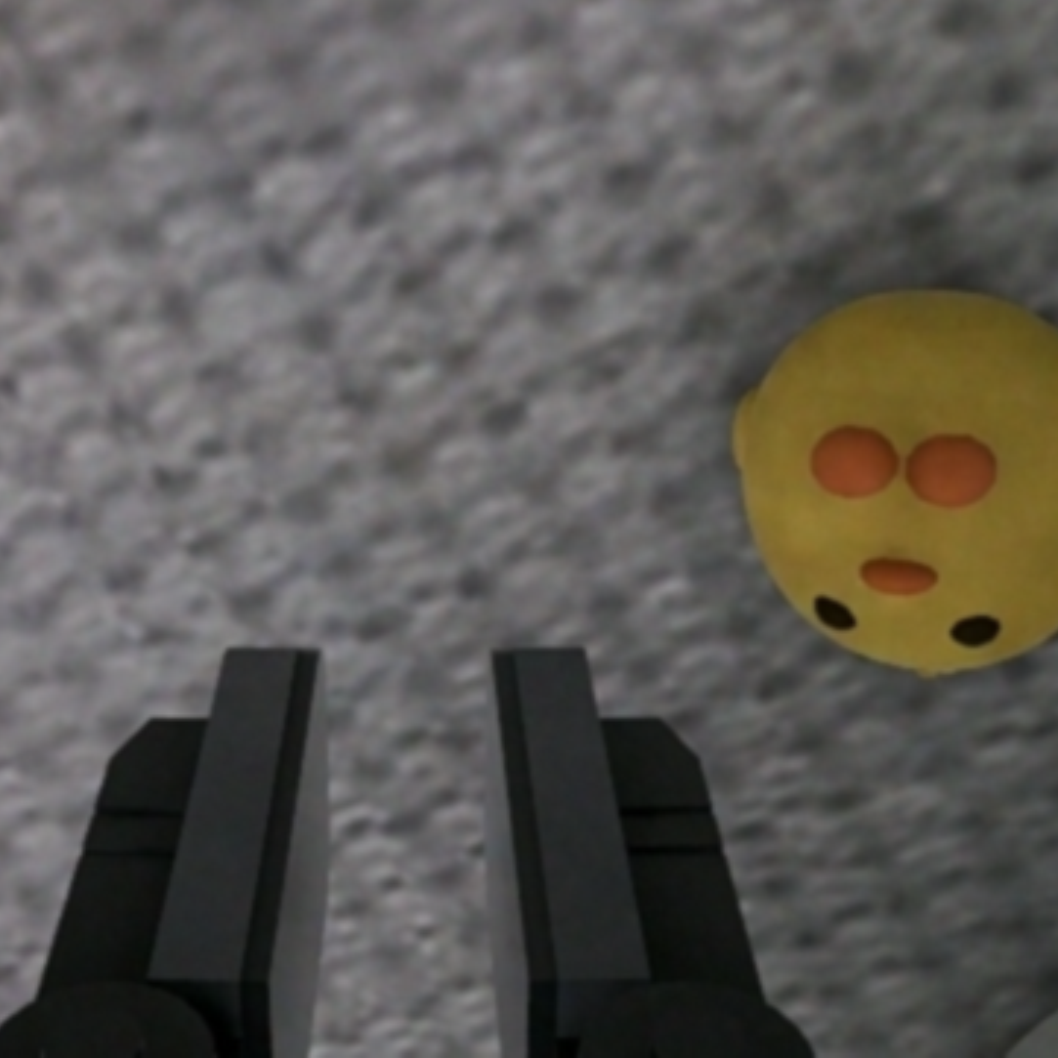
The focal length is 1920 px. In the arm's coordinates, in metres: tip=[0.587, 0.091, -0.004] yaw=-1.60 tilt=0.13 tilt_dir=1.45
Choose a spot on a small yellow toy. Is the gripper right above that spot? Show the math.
Small yellow toy: pixel (965, 514)
Spot straight below the gripper: (499, 416)
Gap right in the image ≈ 0.042 m
Gap up in the image ≈ 0.007 m, after correcting for the viewing angle (in raw pixels, the point is below the landing spot)
Image right, in the arm's axes = (cos(yaw), sin(yaw)) = (cos(-1.60), sin(-1.60)) = (-0.029, -1.000)
Image up, in the arm's axes = (-sin(yaw), cos(yaw)) = (1.000, -0.029)
Move = gap right × image right + gap up × image up = 0.042 × (-0.029, -1.000) + 0.007 × (1.000, -0.029) = (0.006, -0.042) m
New position = tip + move = (0.587, 0.091) + (0.006, -0.042) = (0.593, 0.049) m
Length of the move = √(0.006² + (-0.042)²) = 0.042 m
Lined up (within 0.02 m)? 0.042 ≥ 0.02, so no
